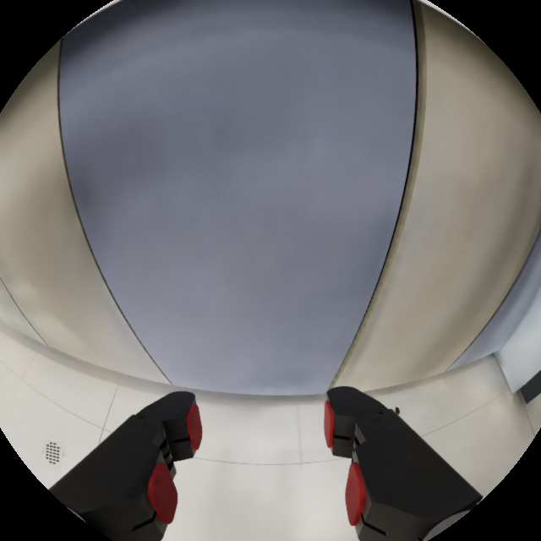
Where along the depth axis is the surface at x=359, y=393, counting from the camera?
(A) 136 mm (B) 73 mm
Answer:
(A) 136 mm
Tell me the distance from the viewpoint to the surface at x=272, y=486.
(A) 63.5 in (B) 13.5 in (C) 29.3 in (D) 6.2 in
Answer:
(B) 13.5 in
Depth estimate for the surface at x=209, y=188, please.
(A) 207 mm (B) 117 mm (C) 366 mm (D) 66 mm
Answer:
(A) 207 mm
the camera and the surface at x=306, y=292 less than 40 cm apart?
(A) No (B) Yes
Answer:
(B) Yes
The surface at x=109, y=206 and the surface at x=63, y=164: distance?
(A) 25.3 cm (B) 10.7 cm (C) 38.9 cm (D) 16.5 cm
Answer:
(B) 10.7 cm
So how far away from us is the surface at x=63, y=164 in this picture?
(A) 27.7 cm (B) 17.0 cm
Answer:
(B) 17.0 cm
